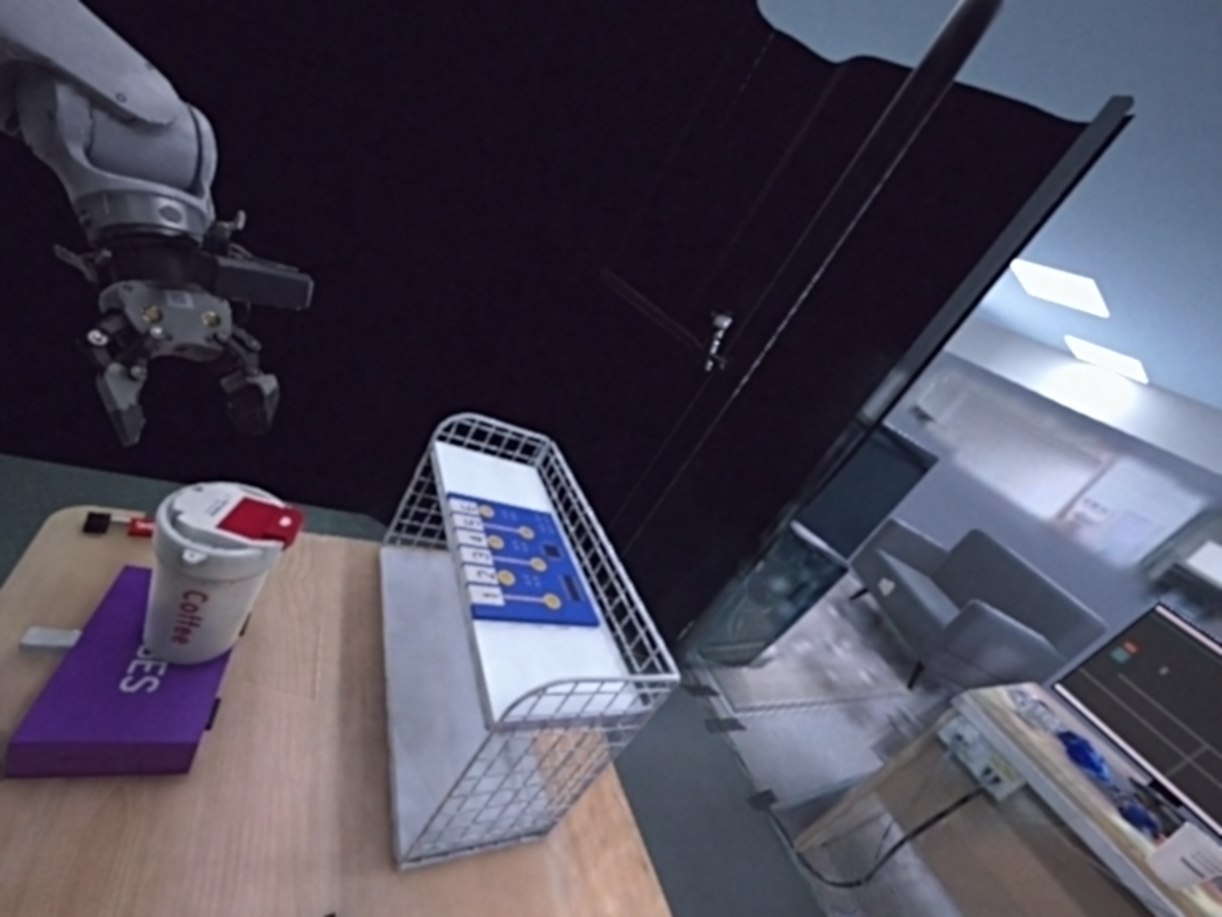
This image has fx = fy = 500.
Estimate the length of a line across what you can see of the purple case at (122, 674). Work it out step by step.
True size ≈ 18.4 cm
Opposite edges: (110, 776), (136, 567)
Size in the image = √((136 − 110)² + (776 − 567)²) = 211 px
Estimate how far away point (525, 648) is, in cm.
44.3
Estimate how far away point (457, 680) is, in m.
0.599
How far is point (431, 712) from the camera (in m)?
0.550
